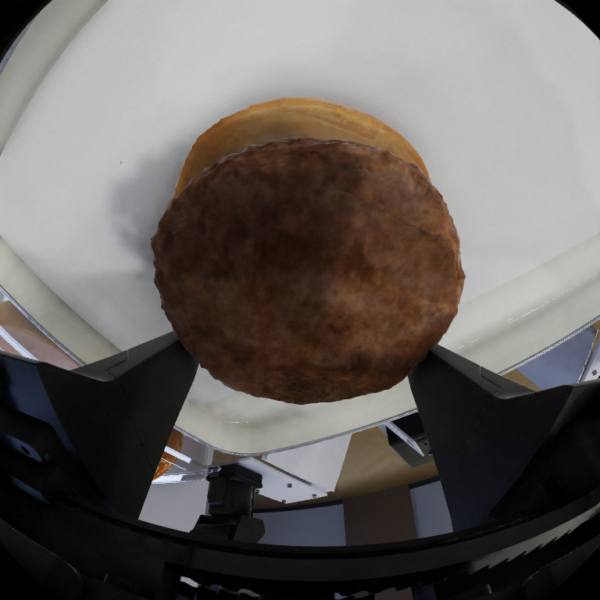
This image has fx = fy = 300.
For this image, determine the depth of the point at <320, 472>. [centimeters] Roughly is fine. Estimated at 49 cm.
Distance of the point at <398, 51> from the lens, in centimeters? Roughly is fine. That's 7 cm.
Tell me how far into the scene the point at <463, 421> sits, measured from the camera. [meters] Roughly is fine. The camera is 0.07 m from the point at <463, 421>.
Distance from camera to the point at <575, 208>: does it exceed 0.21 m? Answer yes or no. no
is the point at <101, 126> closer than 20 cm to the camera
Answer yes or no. yes
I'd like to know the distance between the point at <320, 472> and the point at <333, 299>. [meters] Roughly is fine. Looks like 0.51 m.
